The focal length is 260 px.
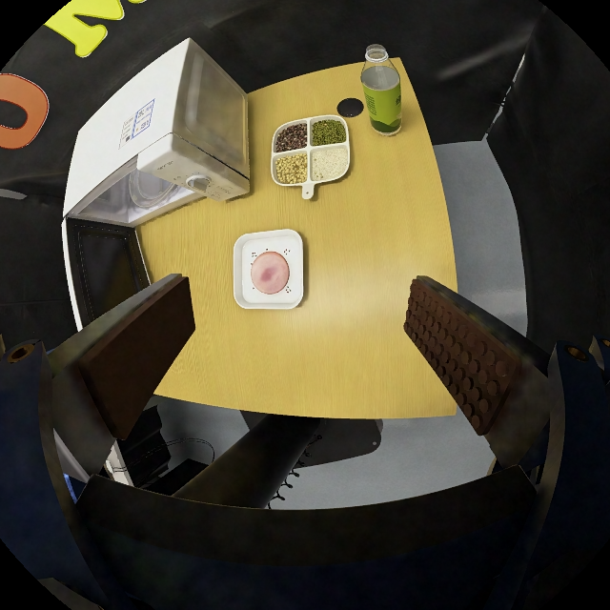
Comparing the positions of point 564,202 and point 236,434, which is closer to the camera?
point 564,202

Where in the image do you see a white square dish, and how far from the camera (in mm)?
(247, 293), 541 mm

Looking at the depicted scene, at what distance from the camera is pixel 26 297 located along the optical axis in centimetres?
73.9

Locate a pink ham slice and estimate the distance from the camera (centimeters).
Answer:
[269,276], 51.7 centimeters

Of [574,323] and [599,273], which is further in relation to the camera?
[574,323]

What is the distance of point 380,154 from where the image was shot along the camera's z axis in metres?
0.440

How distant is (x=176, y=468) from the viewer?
1456mm

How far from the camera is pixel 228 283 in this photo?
0.561 meters

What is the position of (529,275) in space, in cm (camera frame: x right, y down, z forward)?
(100.6, -13.0, 88.2)

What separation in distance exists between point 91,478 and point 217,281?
1.919ft

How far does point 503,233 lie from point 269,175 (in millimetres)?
1053

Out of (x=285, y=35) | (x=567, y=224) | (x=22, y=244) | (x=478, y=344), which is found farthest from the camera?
(x=22, y=244)

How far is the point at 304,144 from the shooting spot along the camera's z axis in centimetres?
47.1

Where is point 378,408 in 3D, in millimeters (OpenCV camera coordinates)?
(142, 199, 470)

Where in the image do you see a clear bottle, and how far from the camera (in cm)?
(382, 83), 28.0 cm

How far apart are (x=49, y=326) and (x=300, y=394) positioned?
1326 mm

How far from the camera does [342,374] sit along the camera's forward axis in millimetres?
490

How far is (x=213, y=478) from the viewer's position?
413 mm

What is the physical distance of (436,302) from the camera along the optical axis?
0.069 metres

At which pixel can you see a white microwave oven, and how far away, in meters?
[209, 147], 0.377 meters

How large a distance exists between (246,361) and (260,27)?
0.845 meters
